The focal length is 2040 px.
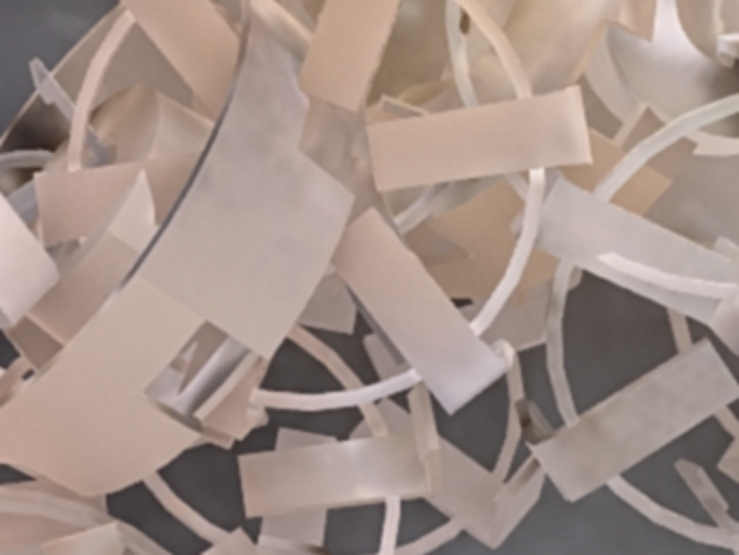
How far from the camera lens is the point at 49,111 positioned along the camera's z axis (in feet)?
0.894

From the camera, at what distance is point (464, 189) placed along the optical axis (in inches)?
9.26

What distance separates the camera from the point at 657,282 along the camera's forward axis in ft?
0.759

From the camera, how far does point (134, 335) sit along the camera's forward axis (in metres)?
0.218

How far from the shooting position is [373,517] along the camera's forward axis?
0.877ft

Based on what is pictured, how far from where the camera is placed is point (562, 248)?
23.0 centimetres

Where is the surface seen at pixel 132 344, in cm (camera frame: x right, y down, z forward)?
(-2.5, 0.7, 21.8)

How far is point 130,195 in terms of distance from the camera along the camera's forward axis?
0.758ft

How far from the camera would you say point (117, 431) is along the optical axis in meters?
0.226

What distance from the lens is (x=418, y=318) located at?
0.752 ft
